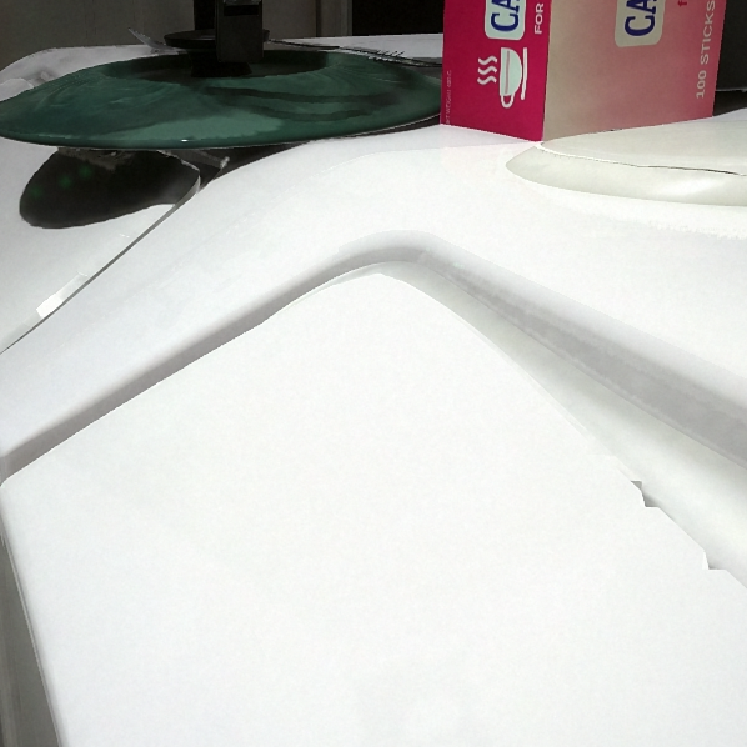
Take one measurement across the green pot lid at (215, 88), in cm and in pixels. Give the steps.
Real size ≈ 21.2 cm
Edges: (10, 98), (435, 78)
Apparent size = √((435 − 10)² + (98 − 78)²) = 425 px
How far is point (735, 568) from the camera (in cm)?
19.4
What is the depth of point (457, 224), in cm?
32.0
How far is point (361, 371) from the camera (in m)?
0.284
